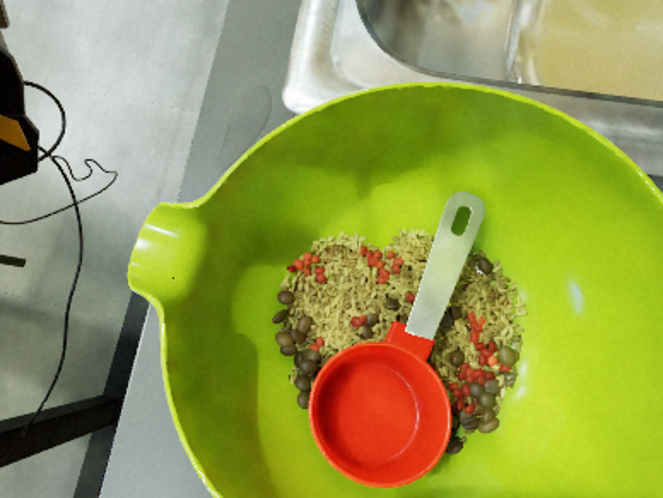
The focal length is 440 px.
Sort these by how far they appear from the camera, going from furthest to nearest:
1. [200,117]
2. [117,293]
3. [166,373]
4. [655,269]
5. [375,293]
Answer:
[117,293] → [200,117] → [375,293] → [655,269] → [166,373]

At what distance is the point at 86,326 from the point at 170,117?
0.609 m

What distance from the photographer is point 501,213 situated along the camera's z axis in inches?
8.69

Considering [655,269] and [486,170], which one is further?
[486,170]

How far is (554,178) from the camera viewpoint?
19.4 centimetres

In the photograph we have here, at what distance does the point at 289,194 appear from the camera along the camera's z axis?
0.209 m

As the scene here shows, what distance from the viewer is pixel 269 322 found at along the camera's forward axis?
0.726 feet

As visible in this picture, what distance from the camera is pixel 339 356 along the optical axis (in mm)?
190

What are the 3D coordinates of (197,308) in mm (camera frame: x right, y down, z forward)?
(-59, 27, 180)

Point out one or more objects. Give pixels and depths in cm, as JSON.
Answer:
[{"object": "red measuring cup", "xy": [388, 433], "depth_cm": 20.9}, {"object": "green bowl", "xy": [633, 375], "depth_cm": 18.1}]

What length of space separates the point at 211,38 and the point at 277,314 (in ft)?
4.062

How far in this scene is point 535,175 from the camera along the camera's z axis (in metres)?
0.199

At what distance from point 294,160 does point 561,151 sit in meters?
0.105

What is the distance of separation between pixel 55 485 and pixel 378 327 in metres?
1.204

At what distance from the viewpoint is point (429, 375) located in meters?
0.193

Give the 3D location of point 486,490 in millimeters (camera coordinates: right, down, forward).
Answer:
(67, 109, 192)

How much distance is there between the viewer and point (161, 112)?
3.952 ft

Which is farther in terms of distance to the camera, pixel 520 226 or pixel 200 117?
pixel 200 117
